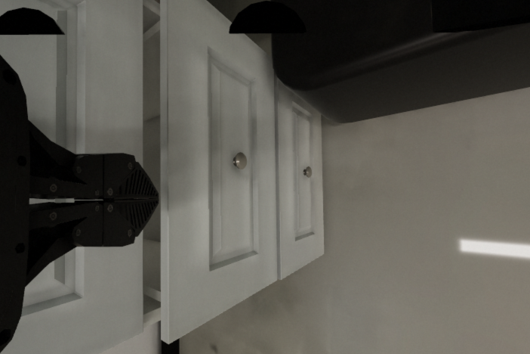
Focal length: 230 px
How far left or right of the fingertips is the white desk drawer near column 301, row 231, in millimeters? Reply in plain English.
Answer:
The left/right gap between the gripper fingers and the white desk drawer near column 301, row 231 measures 202mm to the right.
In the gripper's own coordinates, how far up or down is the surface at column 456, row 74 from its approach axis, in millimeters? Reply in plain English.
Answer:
The up/down offset of the surface at column 456, row 74 from the tool axis, in the tool frame, is 157mm up.
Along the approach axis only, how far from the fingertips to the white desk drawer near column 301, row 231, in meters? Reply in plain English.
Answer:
The forward offset of the white desk drawer near column 301, row 231 from the gripper's fingertips along the tool axis is 0.308m.
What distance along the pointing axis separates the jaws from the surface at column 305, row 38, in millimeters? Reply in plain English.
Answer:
The along-axis distance from the fingertips to the surface at column 305, row 38 works out to 131mm.
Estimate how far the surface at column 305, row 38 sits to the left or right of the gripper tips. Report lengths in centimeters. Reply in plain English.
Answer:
Measured left/right from the fingertips, the surface at column 305, row 38 sits 17.0cm to the right.
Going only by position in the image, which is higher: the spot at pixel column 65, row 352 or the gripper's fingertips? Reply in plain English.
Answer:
The gripper's fingertips are higher in the image.
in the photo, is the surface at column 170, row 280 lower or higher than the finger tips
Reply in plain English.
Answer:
In the photo, the surface at column 170, row 280 appears lower than the finger tips.
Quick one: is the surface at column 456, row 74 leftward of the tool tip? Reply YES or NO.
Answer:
NO.
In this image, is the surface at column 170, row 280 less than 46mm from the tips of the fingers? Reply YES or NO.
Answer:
NO.
